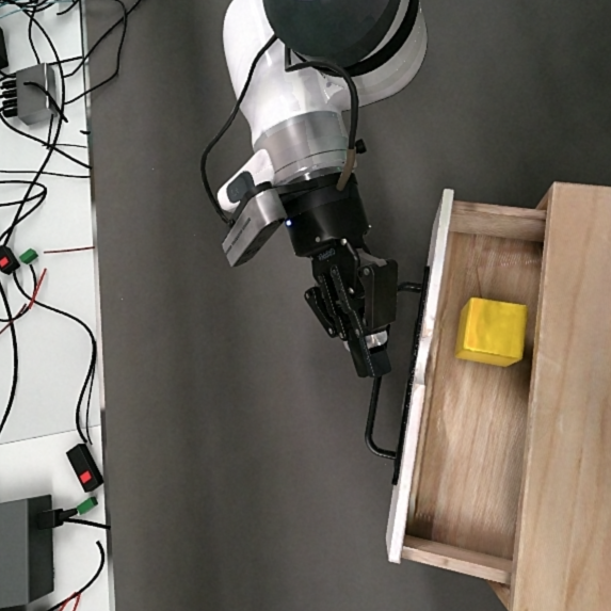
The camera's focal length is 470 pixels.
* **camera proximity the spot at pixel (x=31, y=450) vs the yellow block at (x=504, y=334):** The yellow block at (x=504, y=334)
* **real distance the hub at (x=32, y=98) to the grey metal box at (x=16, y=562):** 687 millimetres
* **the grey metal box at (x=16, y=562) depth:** 559 millimetres
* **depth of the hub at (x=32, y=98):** 774 millimetres
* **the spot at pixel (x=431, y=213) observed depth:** 641 millimetres
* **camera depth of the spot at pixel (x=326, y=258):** 443 millimetres
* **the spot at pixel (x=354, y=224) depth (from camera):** 415 millimetres
